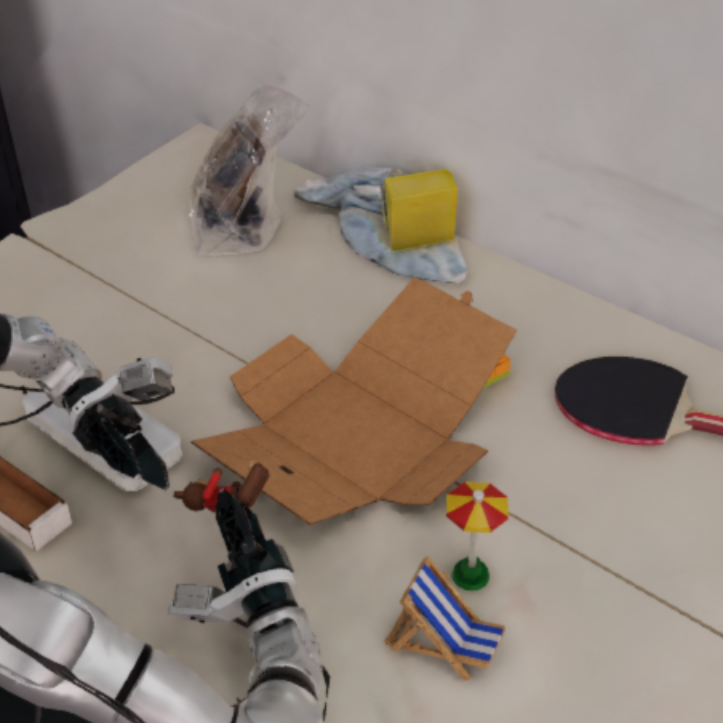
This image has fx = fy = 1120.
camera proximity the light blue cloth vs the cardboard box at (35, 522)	cardboard box
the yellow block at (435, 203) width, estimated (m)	0.1
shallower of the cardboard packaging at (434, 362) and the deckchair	deckchair
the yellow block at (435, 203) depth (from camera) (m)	1.6
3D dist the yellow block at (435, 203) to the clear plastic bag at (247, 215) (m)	0.3
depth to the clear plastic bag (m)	1.6
